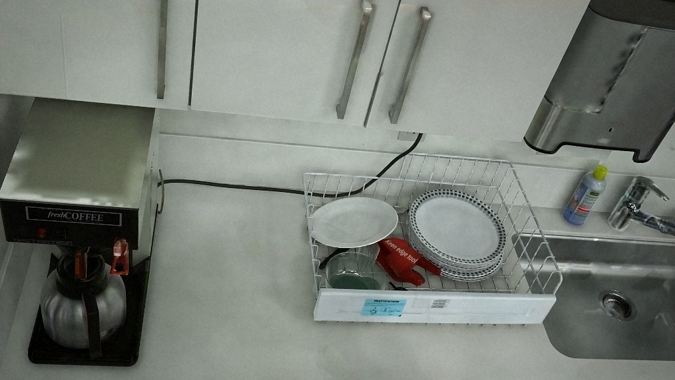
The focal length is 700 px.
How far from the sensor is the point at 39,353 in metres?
1.392

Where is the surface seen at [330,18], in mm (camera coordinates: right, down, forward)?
(-12, -300, 1222)

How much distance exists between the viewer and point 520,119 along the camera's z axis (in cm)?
142.4

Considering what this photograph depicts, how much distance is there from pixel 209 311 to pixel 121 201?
0.489 metres

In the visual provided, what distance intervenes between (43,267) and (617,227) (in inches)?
61.40

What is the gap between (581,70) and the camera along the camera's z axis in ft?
4.959

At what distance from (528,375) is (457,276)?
0.943 ft

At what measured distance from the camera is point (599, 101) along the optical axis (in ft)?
5.138

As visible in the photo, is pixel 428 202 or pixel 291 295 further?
pixel 428 202

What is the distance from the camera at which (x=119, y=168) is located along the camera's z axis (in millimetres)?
1216

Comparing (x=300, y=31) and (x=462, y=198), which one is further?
(x=462, y=198)

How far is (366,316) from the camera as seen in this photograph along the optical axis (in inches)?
62.10

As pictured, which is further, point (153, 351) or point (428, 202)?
point (428, 202)

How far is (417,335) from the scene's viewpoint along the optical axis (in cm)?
163.8

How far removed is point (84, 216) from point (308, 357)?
61.0 centimetres

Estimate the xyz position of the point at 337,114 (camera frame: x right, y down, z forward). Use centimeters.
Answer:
(-0.1, -14.4, 133.6)

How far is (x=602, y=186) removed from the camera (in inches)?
76.44
